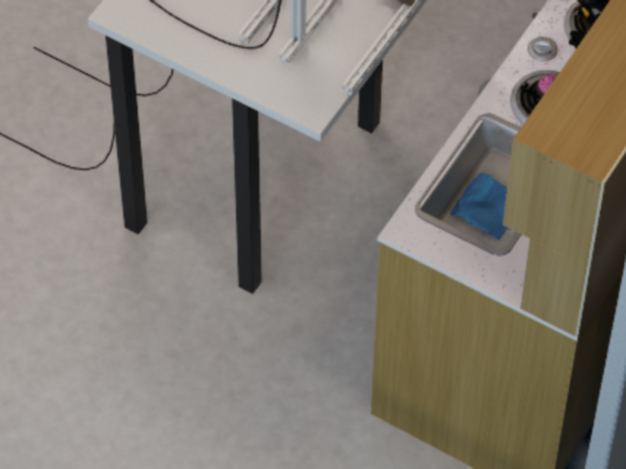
[request] Please determine whether point (101, 191) is closer to the camera than point (591, 85). Answer in JSON.
[reply] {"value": false}
[request] What distance is the blue cloth at (477, 198) from the camera at (cm)? Answer in JSON.
[reply] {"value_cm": 449}
[request] Distance from camera: which is greater, point (607, 266) or point (147, 183)? Answer in JSON.
[reply] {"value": "point (147, 183)"}
[request] Give me the range from the camera to point (100, 309). Use cm. Answer in JSON.
[reply] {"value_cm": 501}
